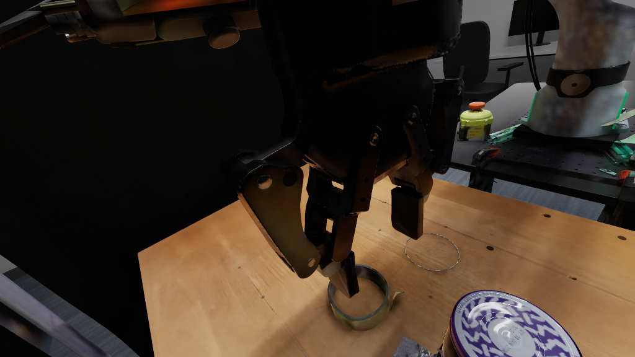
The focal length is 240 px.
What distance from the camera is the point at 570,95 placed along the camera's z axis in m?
0.51

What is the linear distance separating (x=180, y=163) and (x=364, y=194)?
0.60m

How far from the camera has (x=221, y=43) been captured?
5.32 inches

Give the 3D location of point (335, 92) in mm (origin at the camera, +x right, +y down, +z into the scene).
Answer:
(7, -32, 87)

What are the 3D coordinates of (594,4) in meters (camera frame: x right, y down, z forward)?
(0.523, -0.330, 0.445)

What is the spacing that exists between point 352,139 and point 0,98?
24.90 inches

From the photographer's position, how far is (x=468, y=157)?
0.63 metres

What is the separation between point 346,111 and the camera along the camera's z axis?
0.303 feet

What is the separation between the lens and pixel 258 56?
2.318 feet

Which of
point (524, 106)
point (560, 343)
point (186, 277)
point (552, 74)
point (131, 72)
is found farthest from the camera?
point (524, 106)

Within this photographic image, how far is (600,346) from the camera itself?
0.24 m

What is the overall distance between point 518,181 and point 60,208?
0.94 metres

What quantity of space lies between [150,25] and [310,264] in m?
0.13

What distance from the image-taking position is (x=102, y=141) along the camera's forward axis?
478mm

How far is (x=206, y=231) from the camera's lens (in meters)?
0.54

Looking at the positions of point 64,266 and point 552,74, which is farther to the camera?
point 552,74

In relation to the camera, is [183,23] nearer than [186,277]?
Yes

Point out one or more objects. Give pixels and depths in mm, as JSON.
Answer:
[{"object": "tape roll", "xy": [367, 323], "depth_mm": 288}]
